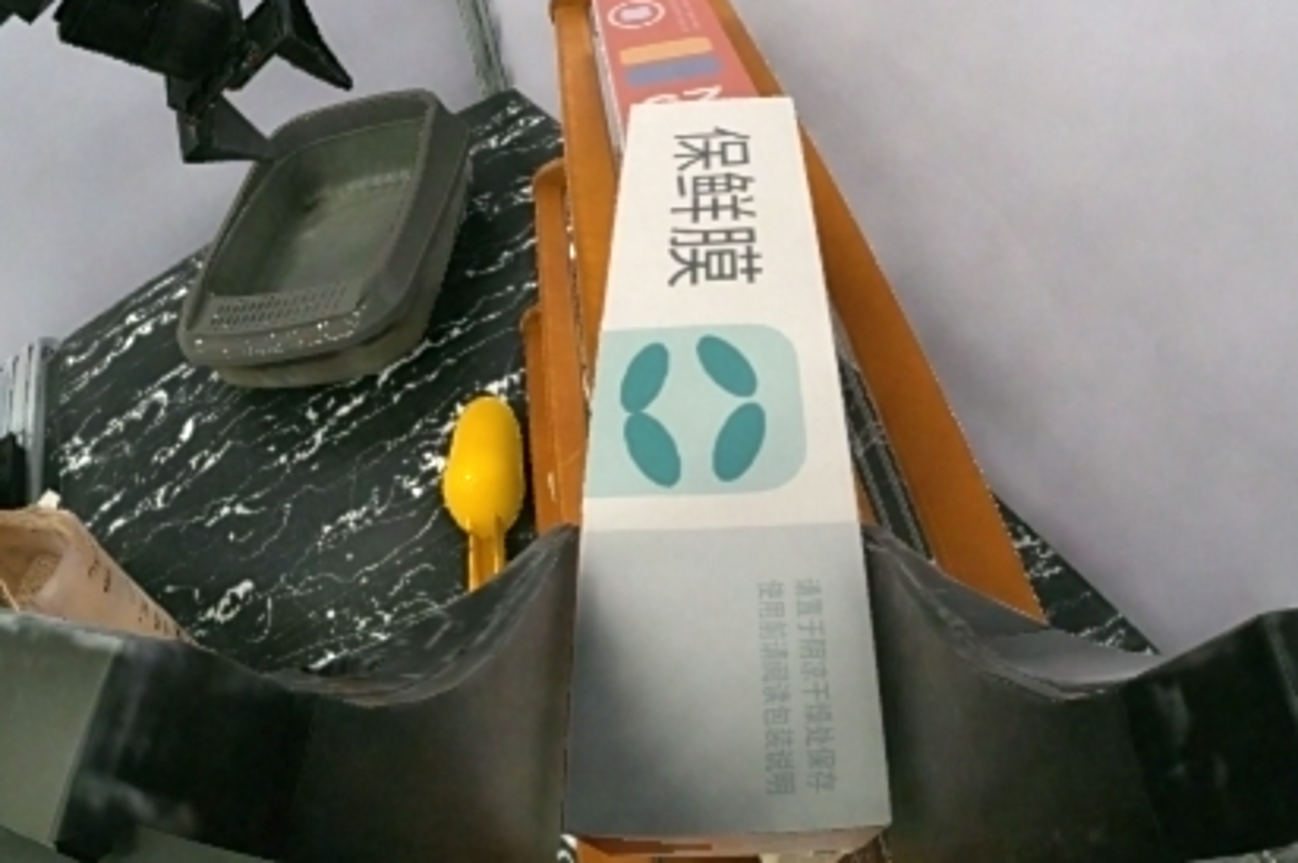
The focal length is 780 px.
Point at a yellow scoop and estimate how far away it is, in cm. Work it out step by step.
Location: (493, 433)
Edge pixels: (445, 494), (522, 494)
Size in the image = 522 - 445 = 77 px
Actual size: about 5.6 cm
Depth = focal length * actual size / size in the image = 780 * 5.6 / 77 = 56.7 cm
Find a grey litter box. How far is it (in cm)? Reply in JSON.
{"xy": [341, 237], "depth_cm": 78.6}
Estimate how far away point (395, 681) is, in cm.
6.7
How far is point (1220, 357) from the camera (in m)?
0.343
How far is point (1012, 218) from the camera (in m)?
0.422
